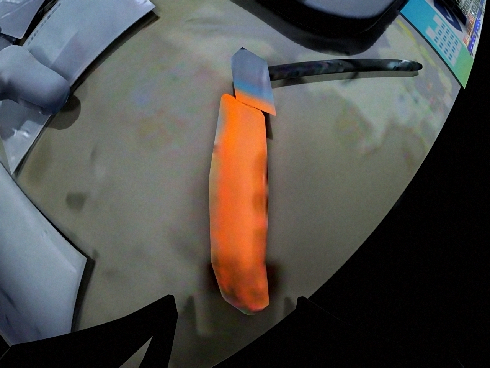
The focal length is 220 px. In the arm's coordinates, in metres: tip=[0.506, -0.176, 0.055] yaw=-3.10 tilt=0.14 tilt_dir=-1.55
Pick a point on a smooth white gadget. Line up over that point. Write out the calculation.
Smooth white gadget: pixel (40, 83)
Where the gripper would land: (237, 282)
Gap right in the image ~ -0.140 m
Gap up in the image ~ 0.129 m
Image right, in the arm's axes = (cos(yaw), sin(yaw)) = (cos(-3.10), sin(-3.10)) = (-0.999, -0.042)
Image up, in the arm's axes = (-sin(yaw), cos(yaw)) = (0.042, -0.999)
Move = gap right * image right + gap up * image up = -0.140 * (-0.999, -0.042) + 0.129 * (0.042, -0.999) = (0.145, -0.123) m
Goal = tip + move = (0.506, -0.176) + (0.145, -0.123) = (0.651, -0.299) m
Length of the move = sqrt(0.145**2 + (-0.123)**2) = 0.190 m
Lined up to begin with (within 0.02 m)? 0.190 >= 0.02, so no
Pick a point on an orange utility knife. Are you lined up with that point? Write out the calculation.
Orange utility knife: pixel (244, 183)
Where the gripper would land: (237, 282)
Gap right in the image ~ 0.004 m
Gap up in the image ~ 0.057 m
Image right, in the arm's axes = (cos(yaw), sin(yaw)) = (cos(-3.10), sin(-3.10)) = (-0.999, -0.042)
Image up, in the arm's axes = (-sin(yaw), cos(yaw)) = (0.042, -0.999)
Move = gap right * image right + gap up * image up = 0.004 * (-0.999, -0.042) + 0.057 * (0.042, -0.999) = (-0.002, -0.057) m
Goal = tip + move = (0.506, -0.176) + (-0.002, -0.057) = (0.504, -0.233) m
Length of the move = sqrt((-0.002)**2 + (-0.057)**2) = 0.057 m
Lined up (within 0.02 m)? 0.057 >= 0.02, so no
